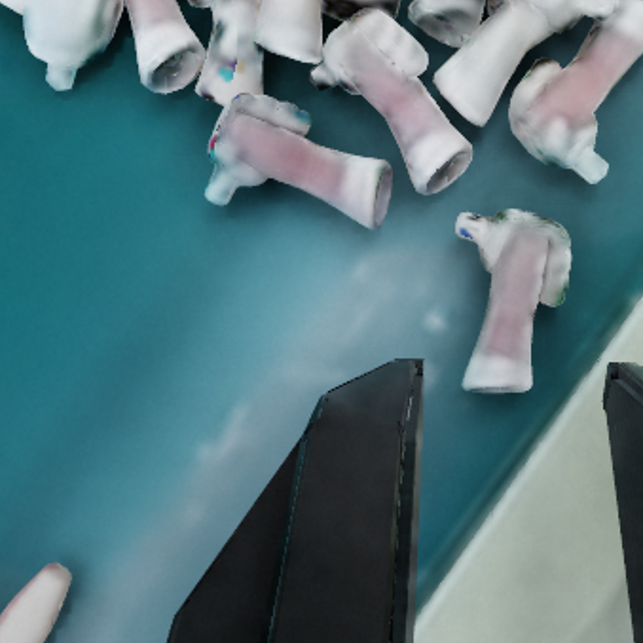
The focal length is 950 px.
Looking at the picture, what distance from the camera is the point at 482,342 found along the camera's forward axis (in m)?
0.12

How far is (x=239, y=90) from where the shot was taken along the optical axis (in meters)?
0.12

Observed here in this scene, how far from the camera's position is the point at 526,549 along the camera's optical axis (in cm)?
12.0

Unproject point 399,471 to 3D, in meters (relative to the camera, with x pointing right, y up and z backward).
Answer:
(0.006, -0.011, -0.068)

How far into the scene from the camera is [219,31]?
0.391 ft

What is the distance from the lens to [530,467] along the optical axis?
121mm

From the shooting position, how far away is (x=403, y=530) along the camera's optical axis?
6.4cm

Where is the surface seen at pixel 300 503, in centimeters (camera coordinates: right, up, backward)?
(-0.1, -1.3, -6.5)

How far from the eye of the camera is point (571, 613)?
0.386ft

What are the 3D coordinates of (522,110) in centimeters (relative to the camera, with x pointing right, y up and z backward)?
(2.4, 2.5, -11.2)

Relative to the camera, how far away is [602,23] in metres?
0.11

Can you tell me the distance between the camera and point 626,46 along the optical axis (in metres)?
0.11
